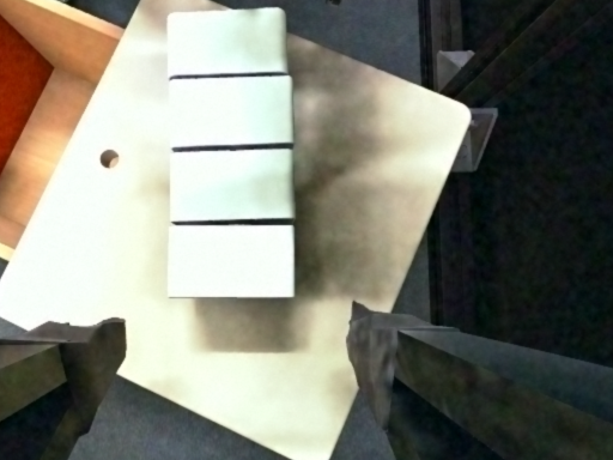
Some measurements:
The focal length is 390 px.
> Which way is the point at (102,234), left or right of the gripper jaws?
Should be left.
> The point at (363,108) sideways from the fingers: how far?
It's 5 cm to the right.
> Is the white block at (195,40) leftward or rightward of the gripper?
Hmm, left.
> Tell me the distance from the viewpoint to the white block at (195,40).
That's 12 cm.
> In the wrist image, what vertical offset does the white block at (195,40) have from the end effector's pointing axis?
Go 8 cm up.
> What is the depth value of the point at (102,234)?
15 cm.
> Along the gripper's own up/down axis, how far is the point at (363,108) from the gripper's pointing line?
Offset is 6 cm up.
